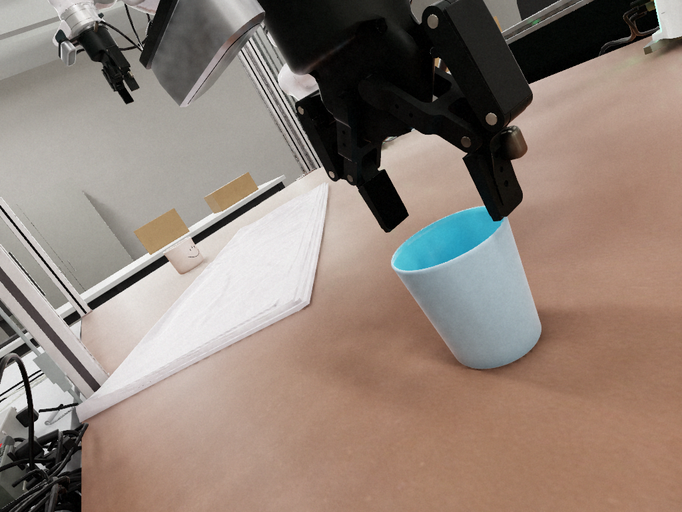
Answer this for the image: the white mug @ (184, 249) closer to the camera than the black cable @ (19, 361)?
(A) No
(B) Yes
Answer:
(A) No
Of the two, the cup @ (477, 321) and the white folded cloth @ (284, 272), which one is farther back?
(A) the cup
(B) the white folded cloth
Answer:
(B) the white folded cloth
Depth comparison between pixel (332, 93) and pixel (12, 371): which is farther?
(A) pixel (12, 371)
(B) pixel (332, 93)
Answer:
(A) pixel (12, 371)
